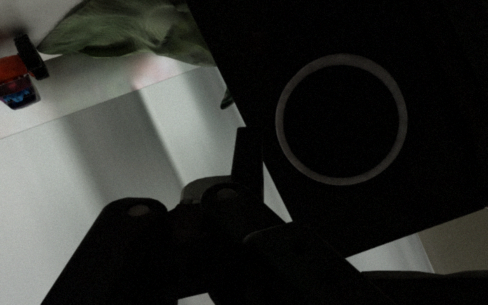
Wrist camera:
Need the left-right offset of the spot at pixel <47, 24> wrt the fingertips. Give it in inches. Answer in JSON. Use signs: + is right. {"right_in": -8}
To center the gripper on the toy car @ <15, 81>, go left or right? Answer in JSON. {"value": "left"}
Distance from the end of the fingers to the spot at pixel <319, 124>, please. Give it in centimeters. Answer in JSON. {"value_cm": 2}
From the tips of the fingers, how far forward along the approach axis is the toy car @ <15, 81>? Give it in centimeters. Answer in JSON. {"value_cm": 23}
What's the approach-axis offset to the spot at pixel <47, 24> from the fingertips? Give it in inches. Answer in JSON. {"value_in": 11}
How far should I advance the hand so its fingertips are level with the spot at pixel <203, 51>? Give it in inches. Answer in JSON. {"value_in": 12}
